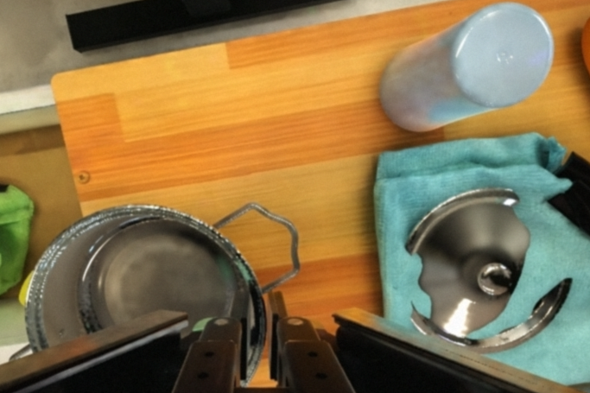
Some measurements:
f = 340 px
The light blue cup is at a depth of 6 inches.
The vector from the pot lid located at (461, 288) to the light blue cup located at (420, 82) has a length of 5 inches.
Along the camera's viewing axis, the pot lid located at (461, 288) is 8 inches out.
